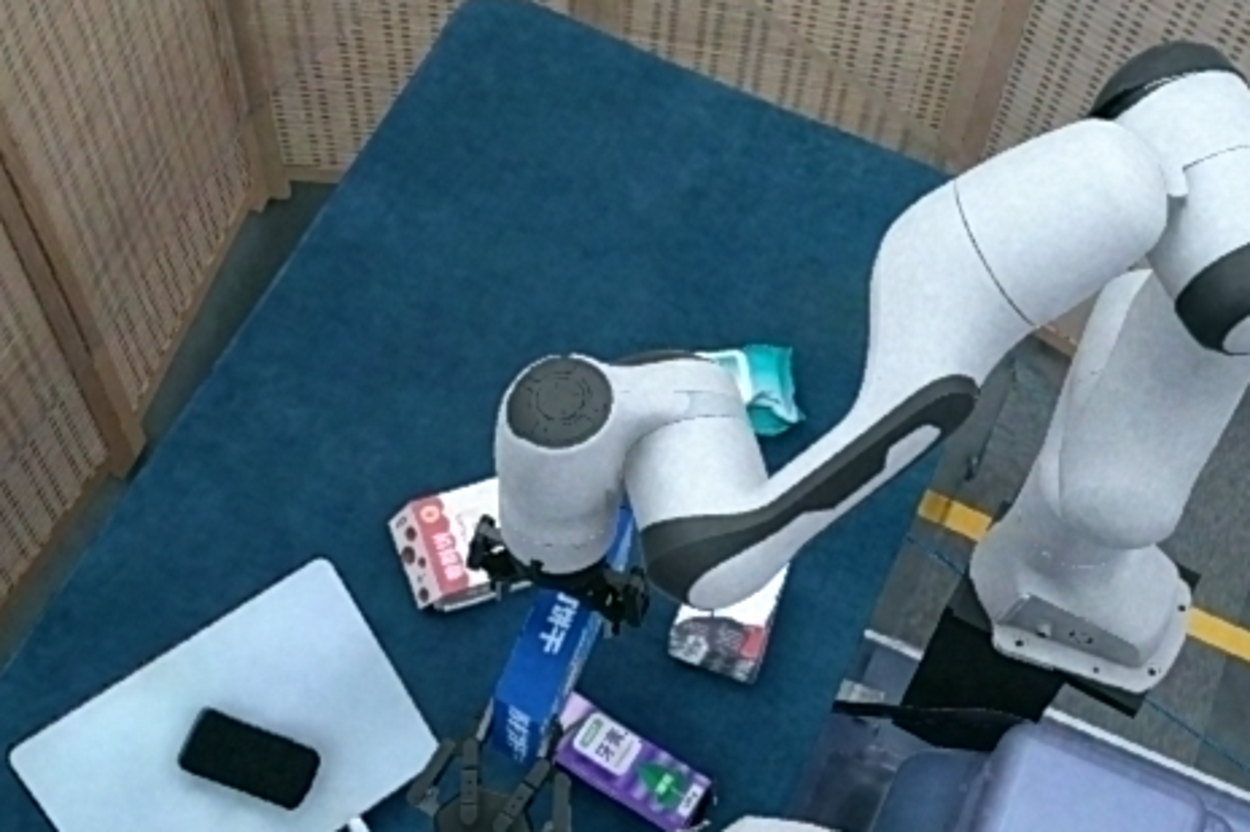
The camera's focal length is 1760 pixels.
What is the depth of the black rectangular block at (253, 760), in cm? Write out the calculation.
Actual span ~ 11.3 cm
Edge pixels: (187, 735), (312, 783)
Span in the image = sqrt((312 - 187)**2 + (783 - 735)**2) = 134 px
Distance from the camera = focal length * actual span / span in the image = 1760 * 11.3 / 134 = 148.4 cm
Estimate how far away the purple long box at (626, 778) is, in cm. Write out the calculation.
Actual span ~ 6.1 cm
Edge pixels: (614, 799), (649, 742)
Span in the image = sqrt((649 - 614)**2 + (799 - 742)**2) = 67 px
Distance from the camera = focal length * actual span / span in the image = 1760 * 6.1 / 67 = 160.2 cm
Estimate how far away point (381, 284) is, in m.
1.842
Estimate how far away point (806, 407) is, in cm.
183.4
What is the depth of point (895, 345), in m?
1.116
